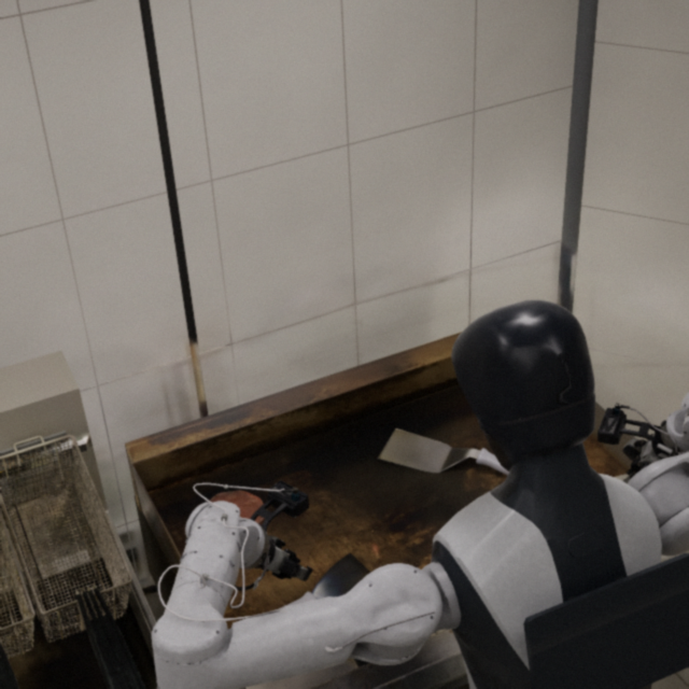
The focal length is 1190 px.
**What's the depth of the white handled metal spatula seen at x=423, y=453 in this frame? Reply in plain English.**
Looks like 250 centimetres.

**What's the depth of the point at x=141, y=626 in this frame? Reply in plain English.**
Looks like 226 centimetres.

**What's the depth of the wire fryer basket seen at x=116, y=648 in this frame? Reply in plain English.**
Looks like 184 centimetres.

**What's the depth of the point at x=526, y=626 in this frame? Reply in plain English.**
Looks like 155 centimetres.

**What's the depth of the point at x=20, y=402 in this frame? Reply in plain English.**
Looks like 216 centimetres.

